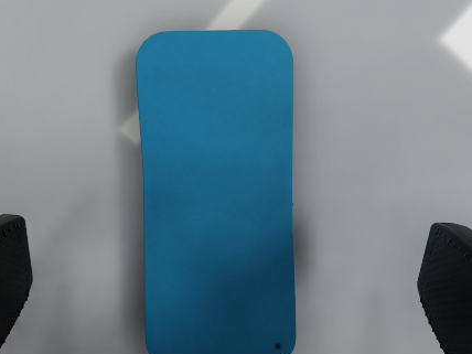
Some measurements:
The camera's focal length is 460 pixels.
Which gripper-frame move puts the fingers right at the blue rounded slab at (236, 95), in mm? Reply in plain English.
3 millimetres right, 29 millimetres up and 37 millimetres forward, relative to the hand.

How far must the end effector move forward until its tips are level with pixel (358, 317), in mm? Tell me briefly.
29 millimetres in the pointing direction.

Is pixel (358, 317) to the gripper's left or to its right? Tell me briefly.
Pixel (358, 317)? right.

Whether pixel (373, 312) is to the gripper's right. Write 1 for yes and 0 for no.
1

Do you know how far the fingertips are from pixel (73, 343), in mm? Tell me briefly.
Estimated at 85 millimetres.

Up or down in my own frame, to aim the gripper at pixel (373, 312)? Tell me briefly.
Shift down.

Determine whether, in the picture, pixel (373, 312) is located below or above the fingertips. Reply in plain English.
Pixel (373, 312) appears below the fingertips in the picture.

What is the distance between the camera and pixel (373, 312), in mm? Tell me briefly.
Its depth is about 168 millimetres.

